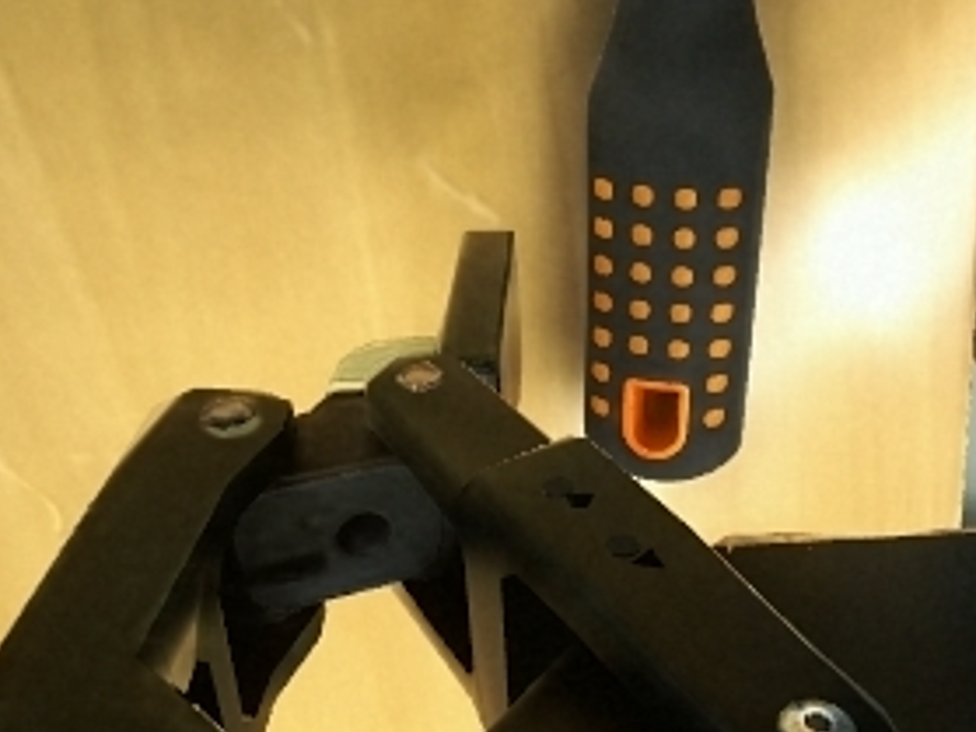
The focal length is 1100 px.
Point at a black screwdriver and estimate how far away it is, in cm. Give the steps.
Pixel: (687, 120)
Edges: (612, 23), (758, 25)
Size in pixels = √((758 - 612)² + (25 - 23)²) = 146 px
True size ≈ 2.1 cm
Depth = focal length · true size / size in pixels = 1100 · 2.1 / 146 = 15.8 cm
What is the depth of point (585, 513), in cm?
8.7
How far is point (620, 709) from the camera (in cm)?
8.0
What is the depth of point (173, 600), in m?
0.09
